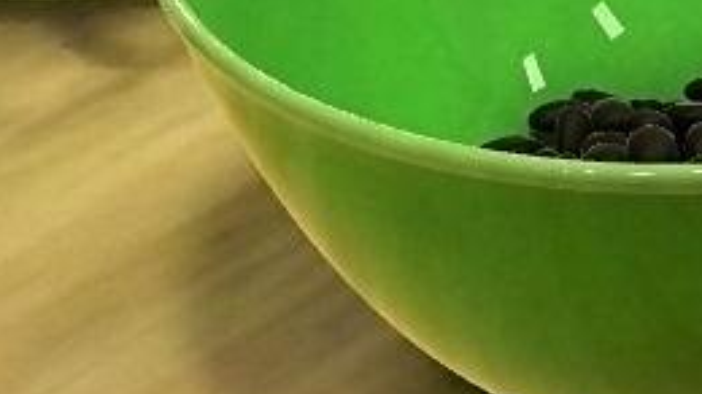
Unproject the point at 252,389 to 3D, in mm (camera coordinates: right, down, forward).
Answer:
(-14, 28, 708)

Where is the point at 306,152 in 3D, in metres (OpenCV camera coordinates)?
(-0.006, -0.006, 0.640)

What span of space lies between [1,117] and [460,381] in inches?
4.46

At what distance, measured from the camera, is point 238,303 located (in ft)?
2.390

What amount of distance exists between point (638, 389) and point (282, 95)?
0.063 meters

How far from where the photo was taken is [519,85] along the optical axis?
0.742 metres

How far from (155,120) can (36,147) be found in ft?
0.064

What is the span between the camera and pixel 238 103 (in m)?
0.649

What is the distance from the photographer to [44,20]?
0.811 meters

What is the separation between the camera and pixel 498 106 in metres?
0.740

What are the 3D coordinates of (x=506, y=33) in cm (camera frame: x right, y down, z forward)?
(2.4, -2.5, 74.3)

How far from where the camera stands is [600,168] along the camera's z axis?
0.612m

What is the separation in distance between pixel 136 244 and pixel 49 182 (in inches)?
0.99

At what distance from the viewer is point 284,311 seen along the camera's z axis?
726mm

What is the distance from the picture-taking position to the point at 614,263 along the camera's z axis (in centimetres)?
62.4

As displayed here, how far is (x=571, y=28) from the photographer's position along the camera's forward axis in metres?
0.747
